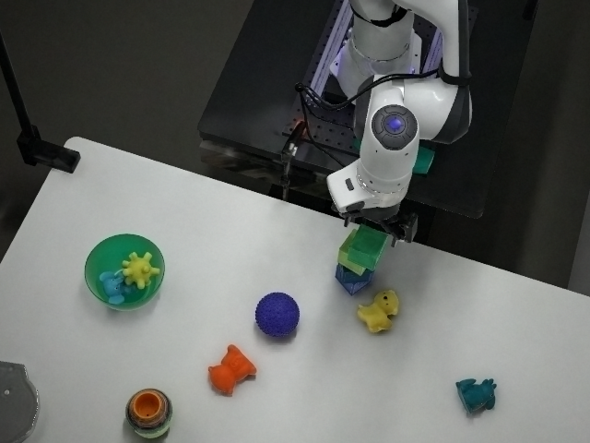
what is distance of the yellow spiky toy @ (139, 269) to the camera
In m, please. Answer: 1.90m
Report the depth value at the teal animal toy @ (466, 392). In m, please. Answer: 1.84m
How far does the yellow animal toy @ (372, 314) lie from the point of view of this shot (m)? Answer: 1.92m
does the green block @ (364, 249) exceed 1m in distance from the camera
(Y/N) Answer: Y
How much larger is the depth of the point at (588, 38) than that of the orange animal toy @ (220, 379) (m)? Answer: 1.42m
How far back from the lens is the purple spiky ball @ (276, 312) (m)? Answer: 1.86m
